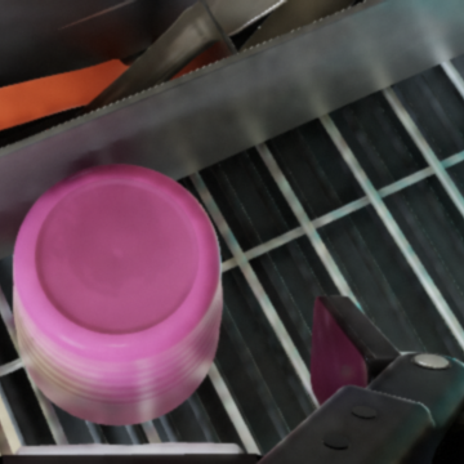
How much more forward travel do the fingers need to be level with the point at (54, 71)? I need it in inches.

4.4

What is the two-direction offset between the gripper axis and the point at (184, 57)? I need it in inches. Positive means right and down.

(0.6, -2.4)

How far left or right of the fingertips is the point at (150, 94)? I need it in inches. Use signs: + is right.

0.2

What is the forward (approach-axis) distance from the jaw tips to the point at (150, 94)? I need it in inches.

1.5

Find the distance between the point at (184, 57) and the camera. I need it in inches.

8.8

Compute the lateral displacement of the point at (54, 71) from the center of the fingertips. I need it in inches. Use signs: + is right.

-1.1

how far is the point at (54, 71) off the gripper line vertically in the hand cam
I need it in inches. Count down as positive.

-2.2

